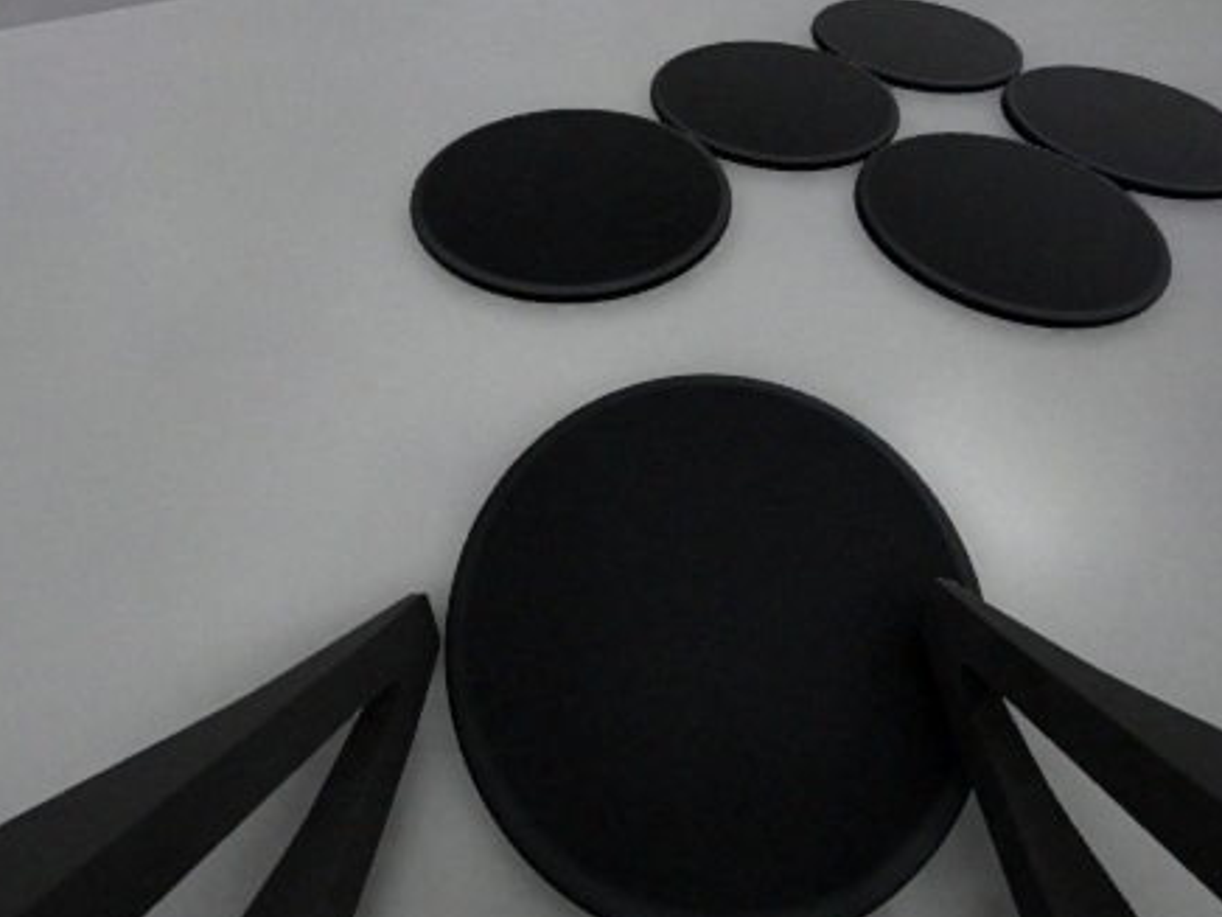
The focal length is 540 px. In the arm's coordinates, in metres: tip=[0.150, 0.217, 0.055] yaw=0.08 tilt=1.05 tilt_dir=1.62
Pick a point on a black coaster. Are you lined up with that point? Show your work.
Black coaster: at (996, 262)
Spot straight below the gripper: (680, 616)
Offset right in the image ≈ 0.107 m
Offset up in the image ≈ 0.114 m
Image right, in the arm's axes = (cos(yaw), sin(yaw)) = (cos(0.08), sin(0.08)) = (0.997, 0.080)
Image up, in the arm's axes = (-sin(yaw), cos(yaw)) = (-0.080, 0.997)
Move = offset right × image right + offset up × image up = 0.107 × (0.997, 0.080) + 0.114 × (-0.080, 0.997) = (0.098, 0.122) m
Goal = tip + move = (0.150, 0.217) + (0.098, 0.122) = (0.248, 0.339) m
Distance to move = √(0.098² + 0.122²) = 0.156 m
Lined up (within 0.02 m)? 0.156 ≥ 0.02, so no
